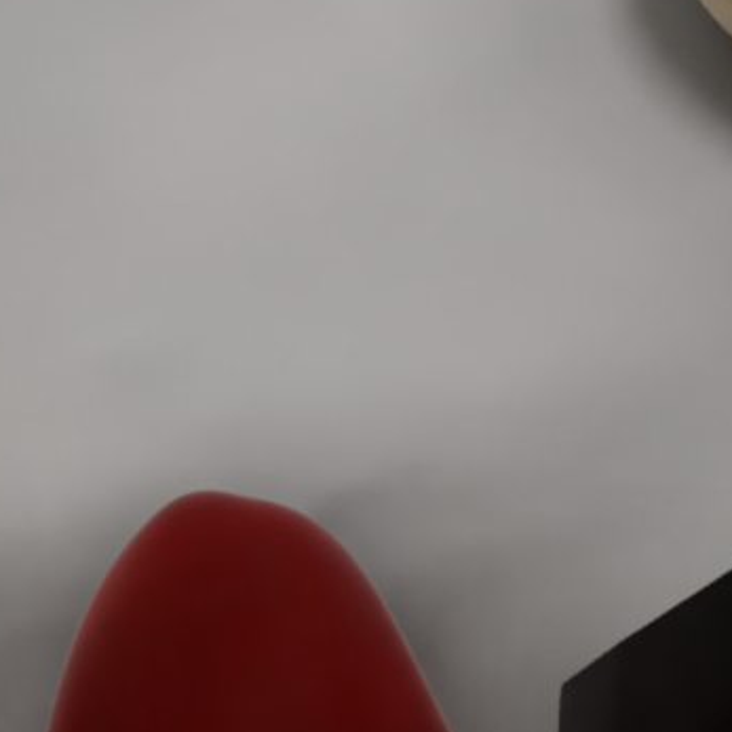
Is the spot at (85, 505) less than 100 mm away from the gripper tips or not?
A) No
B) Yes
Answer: B) Yes
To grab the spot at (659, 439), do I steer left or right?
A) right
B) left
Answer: A) right
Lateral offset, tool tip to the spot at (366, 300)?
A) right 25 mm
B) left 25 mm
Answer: A) right 25 mm
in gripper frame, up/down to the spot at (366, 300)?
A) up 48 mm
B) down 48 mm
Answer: A) up 48 mm
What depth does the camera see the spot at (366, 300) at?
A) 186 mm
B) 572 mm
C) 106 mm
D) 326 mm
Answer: A) 186 mm
